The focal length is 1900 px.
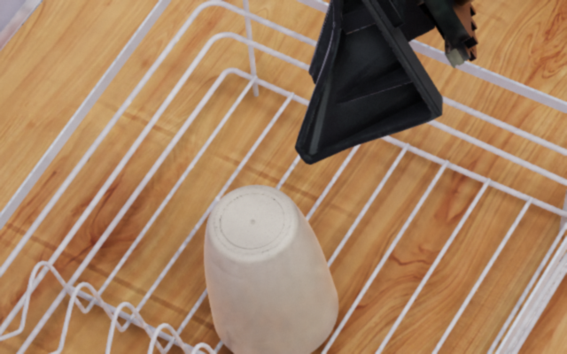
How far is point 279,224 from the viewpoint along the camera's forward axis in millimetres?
1085

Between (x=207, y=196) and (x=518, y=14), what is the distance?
9.83 inches

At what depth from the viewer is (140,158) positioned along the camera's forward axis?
4.201ft

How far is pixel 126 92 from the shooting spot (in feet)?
4.298

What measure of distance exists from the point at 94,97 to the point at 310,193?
6.58 inches

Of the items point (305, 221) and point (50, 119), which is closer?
point (305, 221)

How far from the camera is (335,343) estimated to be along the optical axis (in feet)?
3.907

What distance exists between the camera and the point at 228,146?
50.26 inches

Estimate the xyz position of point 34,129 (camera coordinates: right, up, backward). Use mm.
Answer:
(-172, 33, -1304)

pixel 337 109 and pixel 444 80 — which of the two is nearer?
pixel 337 109

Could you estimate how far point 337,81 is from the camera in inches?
36.97

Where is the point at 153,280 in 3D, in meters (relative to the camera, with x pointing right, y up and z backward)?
(-0.084, -0.067, -1.231)

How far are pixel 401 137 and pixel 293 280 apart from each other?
201 millimetres

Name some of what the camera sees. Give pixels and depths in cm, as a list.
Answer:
- beige cup (264, 295): 109.5 cm
- white dish rack (11, 315): 116.7 cm

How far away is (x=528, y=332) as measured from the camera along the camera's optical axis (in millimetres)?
1149

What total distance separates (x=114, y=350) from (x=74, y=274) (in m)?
0.055

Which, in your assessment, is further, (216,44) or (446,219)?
(216,44)

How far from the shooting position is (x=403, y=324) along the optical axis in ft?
3.909
